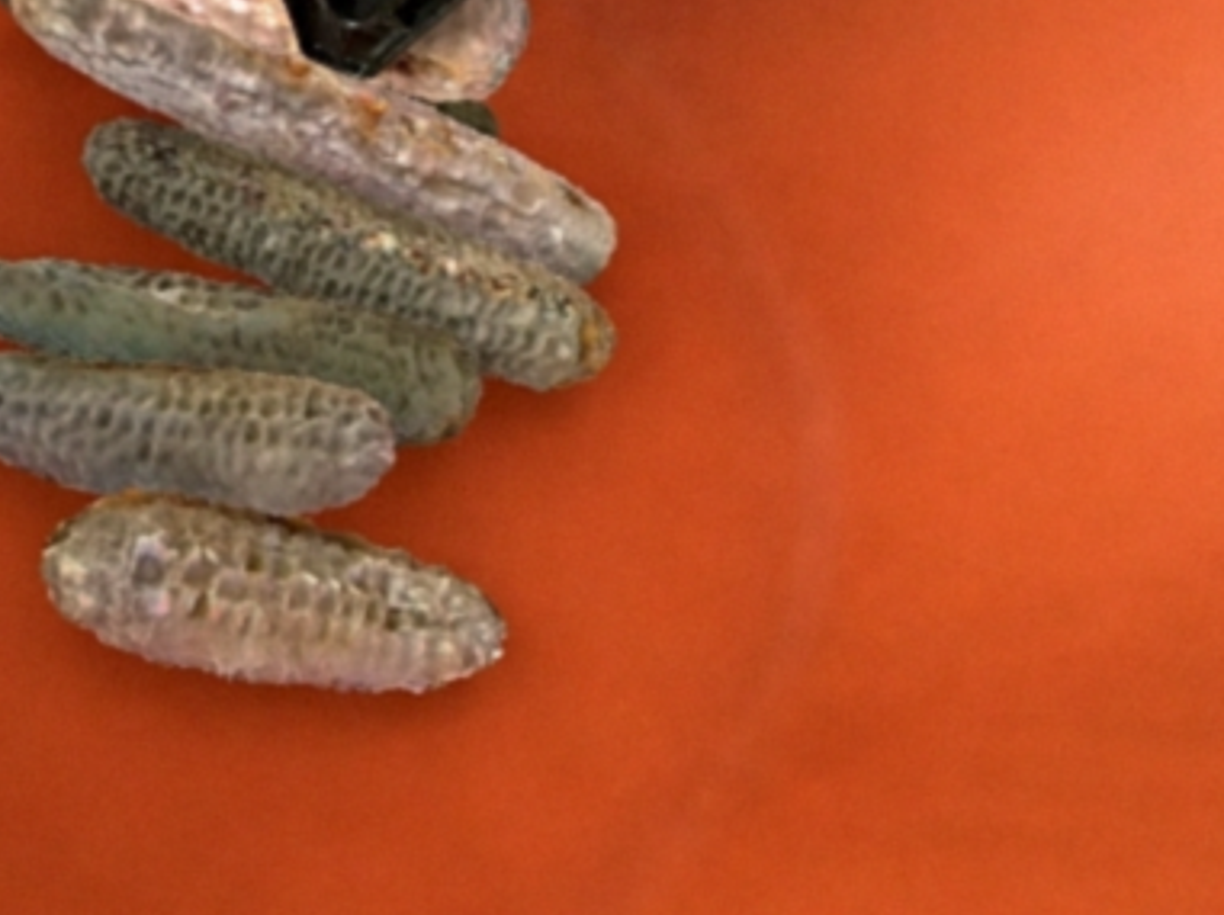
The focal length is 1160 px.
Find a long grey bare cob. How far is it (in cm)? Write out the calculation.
Pixel: (133, 162)
Opposite edges: (84, 142), (610, 359)
Span in pixels = sqrt((610 - 84)^2 + (359 - 142)^2) = 569 px
True span: about 12.7 cm
Depth = focal length * true span / span in pixels = 1160 * 12.7 / 569 = 25.9 cm
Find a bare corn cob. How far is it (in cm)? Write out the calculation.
Pixel: (197, 566)
Opposite edges: (42, 554), (500, 643)
Span in pixels = sqrt((500 - 42)^2 + (643 - 554)^2) = 467 px
True span: about 8.7 cm
Depth = focal length * true span / span in pixels = 1160 * 8.7 / 467 = 21.6 cm
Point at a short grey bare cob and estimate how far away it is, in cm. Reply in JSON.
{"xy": [204, 454], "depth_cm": 21.6}
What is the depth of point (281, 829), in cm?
21.8
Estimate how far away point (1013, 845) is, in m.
0.188
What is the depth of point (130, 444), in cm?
21.6
